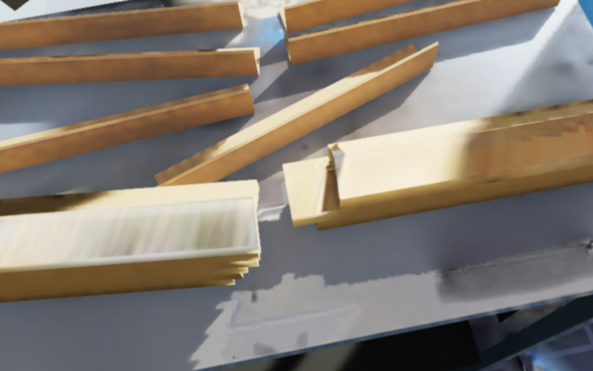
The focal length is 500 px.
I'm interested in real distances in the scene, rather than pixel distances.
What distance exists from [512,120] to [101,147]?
478mm

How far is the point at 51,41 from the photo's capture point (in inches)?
28.23

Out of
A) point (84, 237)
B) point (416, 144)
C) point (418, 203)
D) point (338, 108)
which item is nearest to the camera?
point (84, 237)

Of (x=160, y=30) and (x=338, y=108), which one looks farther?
(x=160, y=30)

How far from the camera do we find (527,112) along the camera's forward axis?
21.04 inches

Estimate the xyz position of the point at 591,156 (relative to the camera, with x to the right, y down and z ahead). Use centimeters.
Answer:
(30.6, -3.0, 51.4)

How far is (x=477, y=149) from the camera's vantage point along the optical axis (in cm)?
50.2

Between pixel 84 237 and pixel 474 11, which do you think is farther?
pixel 474 11

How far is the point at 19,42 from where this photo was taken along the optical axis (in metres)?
0.715

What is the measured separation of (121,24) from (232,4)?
0.153 metres

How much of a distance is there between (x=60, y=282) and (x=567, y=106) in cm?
55.5

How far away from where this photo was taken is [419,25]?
669 mm

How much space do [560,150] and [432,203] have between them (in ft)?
0.458

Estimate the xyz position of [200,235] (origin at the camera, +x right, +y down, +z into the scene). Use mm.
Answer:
(-84, 45, 445)

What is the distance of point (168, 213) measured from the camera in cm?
44.0

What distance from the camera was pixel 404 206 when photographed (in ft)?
1.804

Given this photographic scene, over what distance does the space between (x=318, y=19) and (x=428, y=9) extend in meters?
0.148

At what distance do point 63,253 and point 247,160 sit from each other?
0.765ft

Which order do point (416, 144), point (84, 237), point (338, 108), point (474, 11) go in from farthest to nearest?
point (474, 11) → point (338, 108) → point (416, 144) → point (84, 237)

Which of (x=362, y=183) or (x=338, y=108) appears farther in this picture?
(x=338, y=108)

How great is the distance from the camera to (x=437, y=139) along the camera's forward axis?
49.7 cm

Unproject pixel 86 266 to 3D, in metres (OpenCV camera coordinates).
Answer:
(-0.193, 0.075, 0.469)

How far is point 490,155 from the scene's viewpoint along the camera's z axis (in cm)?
50.5
